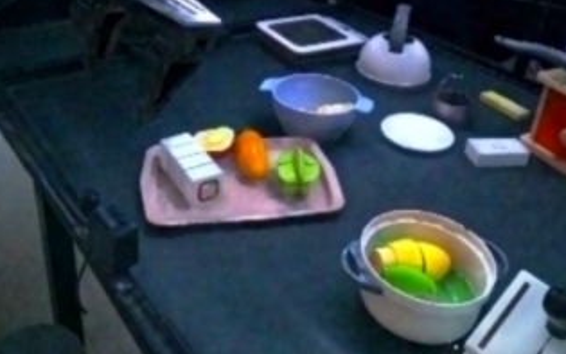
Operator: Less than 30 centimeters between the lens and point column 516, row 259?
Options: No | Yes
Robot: No
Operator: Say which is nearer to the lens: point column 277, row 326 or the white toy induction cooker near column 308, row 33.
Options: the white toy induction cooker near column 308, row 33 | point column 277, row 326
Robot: point column 277, row 326
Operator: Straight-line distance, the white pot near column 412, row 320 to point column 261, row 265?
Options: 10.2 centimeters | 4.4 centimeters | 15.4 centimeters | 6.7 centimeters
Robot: 15.4 centimeters
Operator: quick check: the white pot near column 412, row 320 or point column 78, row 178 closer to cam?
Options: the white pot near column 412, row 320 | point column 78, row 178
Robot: the white pot near column 412, row 320
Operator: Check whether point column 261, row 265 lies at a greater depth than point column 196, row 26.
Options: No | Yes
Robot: Yes
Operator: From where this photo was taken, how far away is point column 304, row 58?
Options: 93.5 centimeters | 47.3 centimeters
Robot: 93.5 centimeters
